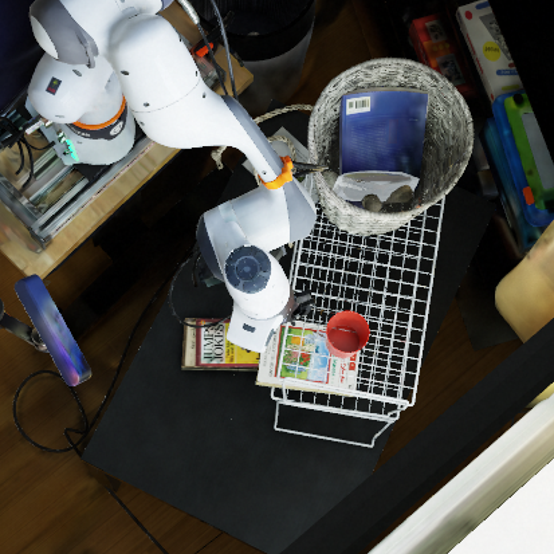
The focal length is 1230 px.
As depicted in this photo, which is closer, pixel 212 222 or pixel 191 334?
pixel 212 222

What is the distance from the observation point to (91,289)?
3002mm

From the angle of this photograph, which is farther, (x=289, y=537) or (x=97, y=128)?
(x=289, y=537)

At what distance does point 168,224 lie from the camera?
3.058 metres

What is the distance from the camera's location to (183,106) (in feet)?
5.594

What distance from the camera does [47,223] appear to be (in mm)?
2332

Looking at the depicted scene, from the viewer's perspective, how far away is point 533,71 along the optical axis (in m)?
2.712

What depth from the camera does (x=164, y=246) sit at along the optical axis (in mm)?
3042

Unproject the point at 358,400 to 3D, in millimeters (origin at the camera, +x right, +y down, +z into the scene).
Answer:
(172, 259, 2585)

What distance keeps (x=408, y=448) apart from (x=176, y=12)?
2.089 m

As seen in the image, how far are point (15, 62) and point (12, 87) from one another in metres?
0.054

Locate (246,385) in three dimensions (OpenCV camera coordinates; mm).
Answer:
(-65, 228, 2580)

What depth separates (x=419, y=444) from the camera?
52.3 cm

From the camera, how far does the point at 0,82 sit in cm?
236.7

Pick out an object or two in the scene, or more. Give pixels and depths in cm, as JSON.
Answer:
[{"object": "grey wicker basket", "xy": [441, 158], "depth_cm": 216.9}]

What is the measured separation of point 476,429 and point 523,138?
2351 mm

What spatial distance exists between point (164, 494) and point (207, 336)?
1.107 feet
